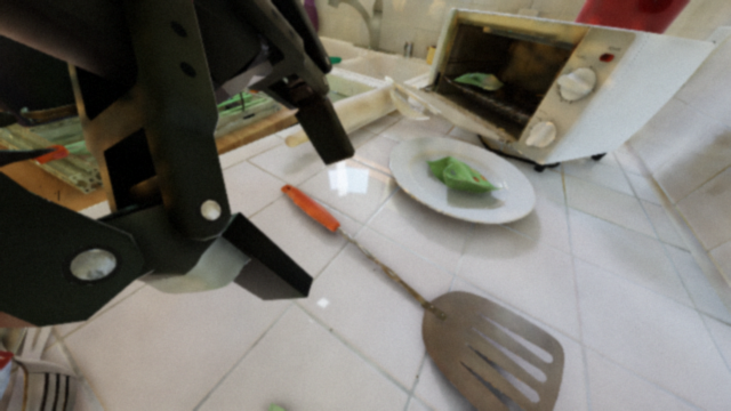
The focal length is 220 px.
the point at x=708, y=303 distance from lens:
233 millimeters
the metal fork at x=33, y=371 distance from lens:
121 millimeters
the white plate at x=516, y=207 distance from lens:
285 millimeters
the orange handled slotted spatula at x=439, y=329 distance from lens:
179 millimeters
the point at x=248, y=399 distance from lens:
143 millimeters
